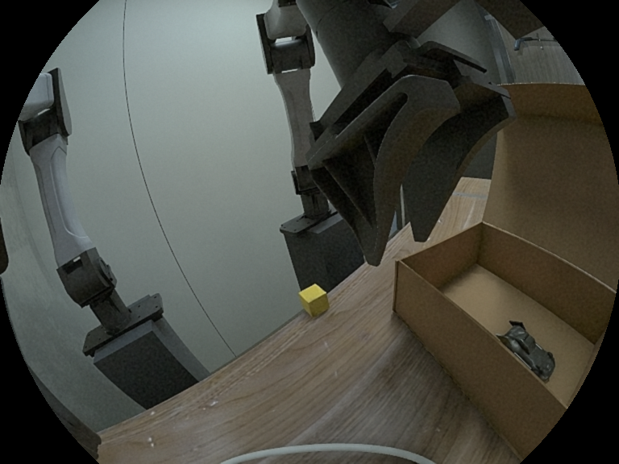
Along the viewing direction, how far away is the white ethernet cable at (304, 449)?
7.9 centimeters.
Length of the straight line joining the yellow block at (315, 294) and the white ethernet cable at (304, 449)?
16.2 centimeters.
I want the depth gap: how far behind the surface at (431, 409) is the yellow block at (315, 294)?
12.9 centimeters.
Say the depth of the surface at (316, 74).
120.2 centimeters.
